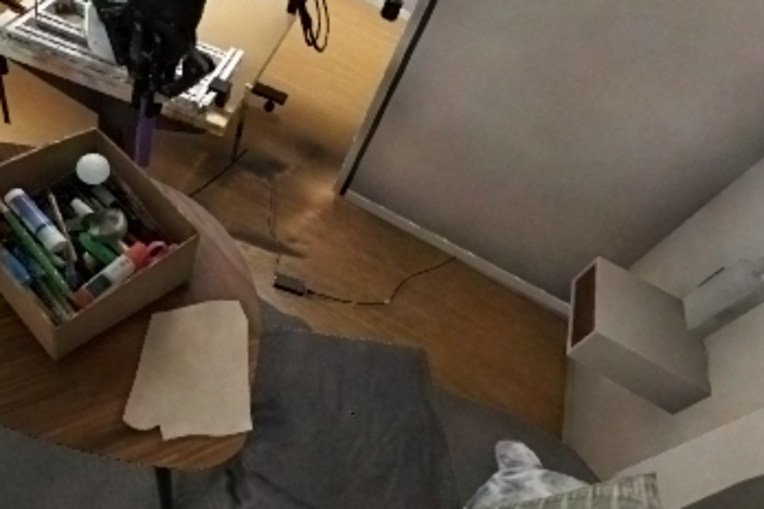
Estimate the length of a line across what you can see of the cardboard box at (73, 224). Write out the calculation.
Actual size ≈ 25.1 cm
Opposite edges: (29, 151), (128, 315)
Apparent size = √((128 − 29)² + (315 − 151)²) = 192 px
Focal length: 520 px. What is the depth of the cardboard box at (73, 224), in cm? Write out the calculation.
Distance from the camera = focal length × actual size / apparent size = 520 × 25.1 / 192 = 68.0 cm
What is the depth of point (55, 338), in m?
0.562
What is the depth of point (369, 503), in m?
1.017
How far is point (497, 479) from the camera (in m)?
1.087
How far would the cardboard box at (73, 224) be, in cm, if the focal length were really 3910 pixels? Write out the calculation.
Distance from the camera = focal length × actual size / apparent size = 3910 × 25.1 / 192 = 511.2 cm
